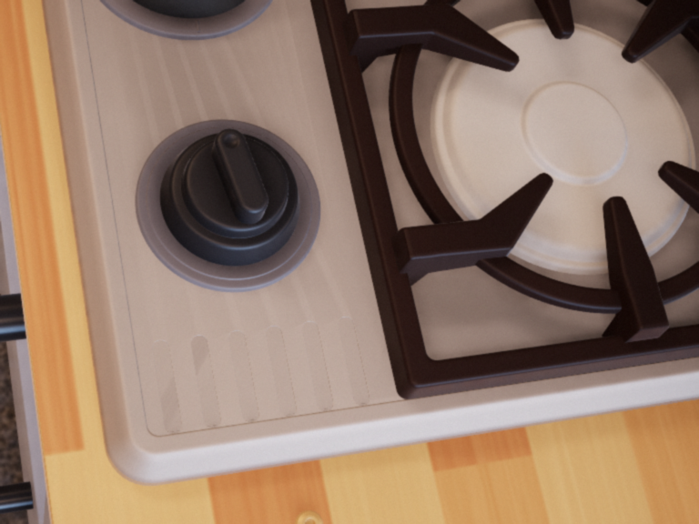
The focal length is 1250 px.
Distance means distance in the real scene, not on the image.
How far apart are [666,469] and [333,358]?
0.101 m

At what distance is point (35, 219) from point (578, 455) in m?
0.160

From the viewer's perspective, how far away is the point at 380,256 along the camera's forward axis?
1.069 ft

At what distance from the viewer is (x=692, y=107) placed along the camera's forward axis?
379mm

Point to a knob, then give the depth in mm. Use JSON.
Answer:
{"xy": [238, 175], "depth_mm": 310}

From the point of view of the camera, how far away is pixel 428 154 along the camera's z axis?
0.351m

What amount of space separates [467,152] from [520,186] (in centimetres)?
1.8

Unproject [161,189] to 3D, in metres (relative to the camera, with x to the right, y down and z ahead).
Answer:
(-0.049, -0.019, 0.324)

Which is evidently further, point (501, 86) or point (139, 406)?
point (501, 86)

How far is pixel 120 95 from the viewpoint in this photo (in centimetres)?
33.5

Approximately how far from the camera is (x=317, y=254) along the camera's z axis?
332 mm

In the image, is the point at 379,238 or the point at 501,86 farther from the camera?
the point at 501,86

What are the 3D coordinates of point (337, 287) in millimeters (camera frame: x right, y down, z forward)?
(-3, 7, 330)

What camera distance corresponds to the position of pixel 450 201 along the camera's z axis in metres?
0.347

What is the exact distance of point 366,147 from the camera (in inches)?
13.21

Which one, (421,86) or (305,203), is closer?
(305,203)

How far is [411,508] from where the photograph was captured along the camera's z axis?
12.82 inches

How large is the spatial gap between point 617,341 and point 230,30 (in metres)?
0.136
